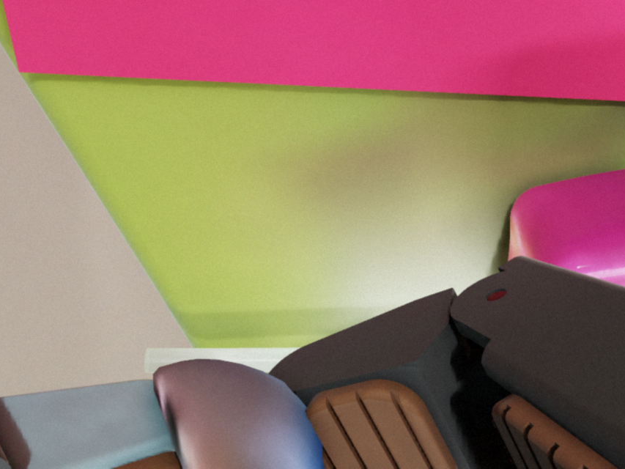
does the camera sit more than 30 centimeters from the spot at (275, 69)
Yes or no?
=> no
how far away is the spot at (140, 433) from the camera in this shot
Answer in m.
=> The depth of the spot at (140, 433) is 0.072 meters.
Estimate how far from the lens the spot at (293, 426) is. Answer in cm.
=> The range from the camera to the spot at (293, 426) is 7.1 centimeters.
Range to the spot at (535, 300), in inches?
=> Seen from the camera, the spot at (535, 300) lies at a depth of 2.7 inches.
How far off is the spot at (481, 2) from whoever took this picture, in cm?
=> In this image, the depth of the spot at (481, 2) is roughly 13.4 centimeters.
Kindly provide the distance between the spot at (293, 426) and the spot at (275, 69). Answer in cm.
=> Taking depth into account, the spot at (293, 426) and the spot at (275, 69) are 9.1 centimeters apart.
